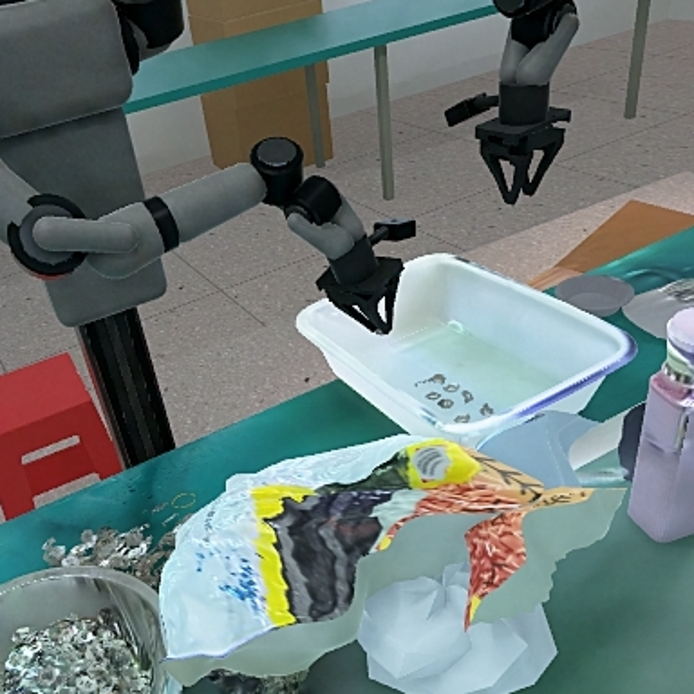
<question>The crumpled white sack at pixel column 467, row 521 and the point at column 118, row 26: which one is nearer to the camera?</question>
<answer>the crumpled white sack at pixel column 467, row 521</answer>
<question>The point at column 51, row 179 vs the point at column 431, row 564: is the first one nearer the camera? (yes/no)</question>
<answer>no</answer>
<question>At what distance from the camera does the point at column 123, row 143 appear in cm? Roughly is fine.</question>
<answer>97 cm</answer>
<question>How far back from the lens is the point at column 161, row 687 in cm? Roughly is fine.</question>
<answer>61 cm</answer>
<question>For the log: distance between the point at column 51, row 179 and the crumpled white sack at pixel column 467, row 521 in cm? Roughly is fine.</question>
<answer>67 cm</answer>
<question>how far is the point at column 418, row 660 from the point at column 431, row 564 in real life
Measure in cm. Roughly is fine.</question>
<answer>8 cm</answer>
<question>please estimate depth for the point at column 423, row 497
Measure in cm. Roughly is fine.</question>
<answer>66 cm</answer>
